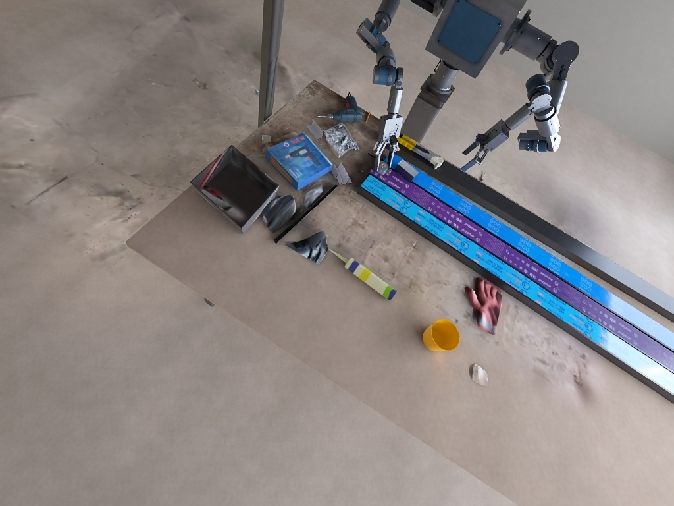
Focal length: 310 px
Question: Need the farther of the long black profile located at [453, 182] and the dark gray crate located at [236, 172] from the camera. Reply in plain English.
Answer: The long black profile is the more distant one.

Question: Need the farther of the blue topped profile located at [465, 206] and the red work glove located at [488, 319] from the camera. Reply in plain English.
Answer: The blue topped profile is the more distant one.

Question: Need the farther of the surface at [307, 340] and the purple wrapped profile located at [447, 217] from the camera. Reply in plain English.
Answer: The purple wrapped profile located at [447, 217] is the more distant one.

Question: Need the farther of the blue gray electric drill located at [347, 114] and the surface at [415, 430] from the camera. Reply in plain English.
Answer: The blue gray electric drill located at [347, 114] is the more distant one.

